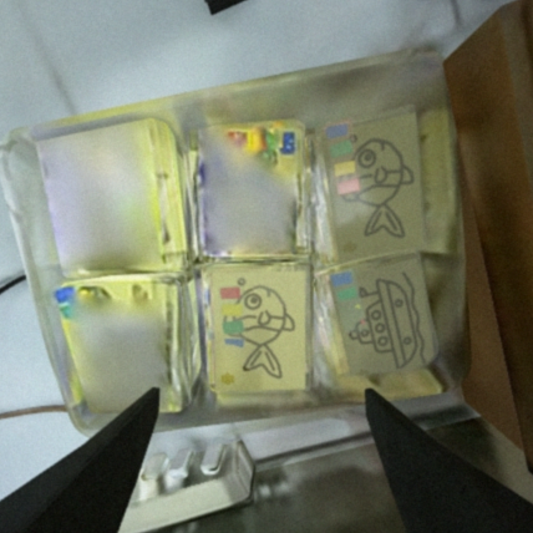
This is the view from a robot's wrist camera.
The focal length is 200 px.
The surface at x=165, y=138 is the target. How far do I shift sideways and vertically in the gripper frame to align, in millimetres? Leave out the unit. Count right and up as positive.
[-79, 170]
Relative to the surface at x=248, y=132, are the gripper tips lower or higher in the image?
lower
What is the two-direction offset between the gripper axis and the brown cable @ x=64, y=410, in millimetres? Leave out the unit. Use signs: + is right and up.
[-255, -117]
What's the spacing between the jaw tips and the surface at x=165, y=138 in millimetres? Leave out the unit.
199
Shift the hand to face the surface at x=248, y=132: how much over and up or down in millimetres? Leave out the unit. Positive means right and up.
[-12, 185]
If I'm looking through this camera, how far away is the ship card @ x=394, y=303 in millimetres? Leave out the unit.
184
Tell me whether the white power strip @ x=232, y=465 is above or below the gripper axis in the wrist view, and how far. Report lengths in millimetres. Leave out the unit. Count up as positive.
-166
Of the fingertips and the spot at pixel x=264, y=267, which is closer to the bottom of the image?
the fingertips
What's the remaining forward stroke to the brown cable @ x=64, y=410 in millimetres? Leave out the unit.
180
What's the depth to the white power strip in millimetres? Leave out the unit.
231
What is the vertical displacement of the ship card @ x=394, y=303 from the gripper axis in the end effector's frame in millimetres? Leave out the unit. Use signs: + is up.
32
